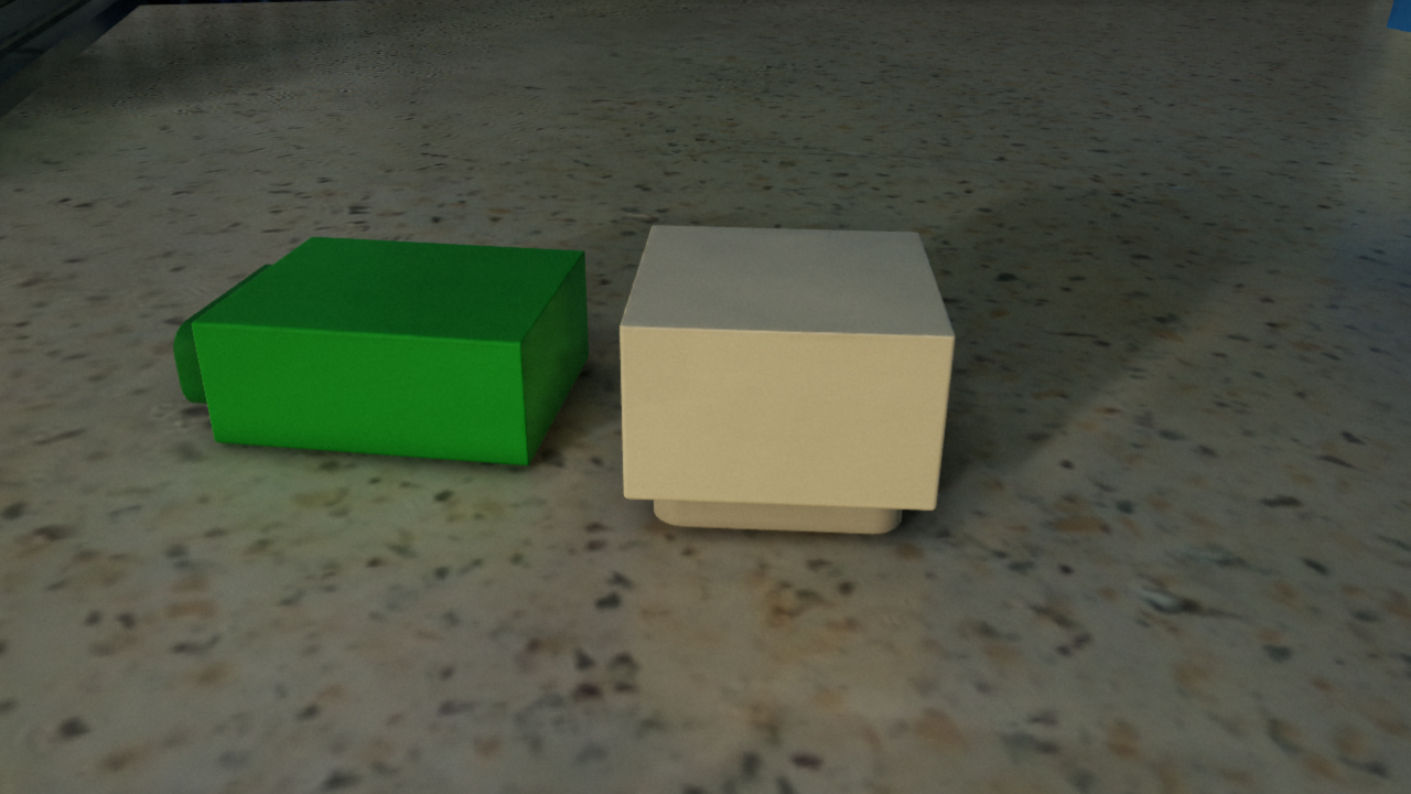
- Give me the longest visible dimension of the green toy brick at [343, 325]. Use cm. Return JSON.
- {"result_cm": 5.0}
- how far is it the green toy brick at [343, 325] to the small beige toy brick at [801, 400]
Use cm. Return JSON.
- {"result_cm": 5.4}
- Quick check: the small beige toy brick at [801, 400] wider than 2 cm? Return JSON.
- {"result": true}
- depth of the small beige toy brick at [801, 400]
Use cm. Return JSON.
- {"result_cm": 11.2}
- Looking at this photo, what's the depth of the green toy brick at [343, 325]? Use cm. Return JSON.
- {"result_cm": 13.0}
